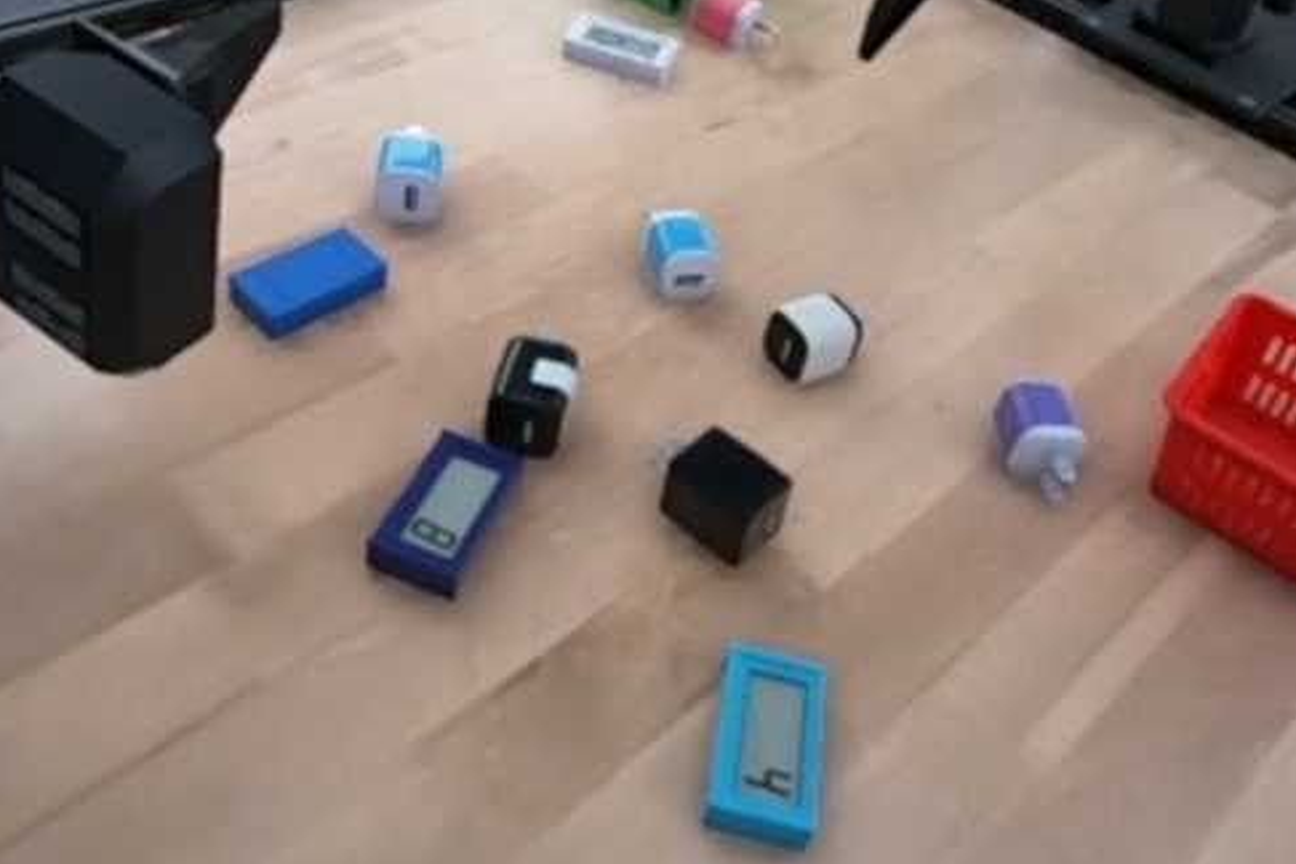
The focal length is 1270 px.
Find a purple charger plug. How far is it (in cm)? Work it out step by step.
Position in the image: (1049, 452)
Edges: (1016, 381), (1058, 476)
Span in the image = √((1058 − 1016)² + (476 − 381)²) = 104 px
Real span ≈ 4.4 cm
Distance from the camera = focal length × real span ÷ span in the image = 1270 × 4.4 ÷ 104 = 53.7 cm
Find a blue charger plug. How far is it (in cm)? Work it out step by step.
Position in the image: (670, 265)
Edges: (681, 211), (681, 298)
Span in the image = 298 − 211 = 87 px
Real span ≈ 4.1 cm
Distance from the camera = focal length × real span ÷ span in the image = 1270 × 4.1 ÷ 87 = 59.9 cm
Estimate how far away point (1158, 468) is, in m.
0.53
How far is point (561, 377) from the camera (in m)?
0.49
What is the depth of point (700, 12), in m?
0.77
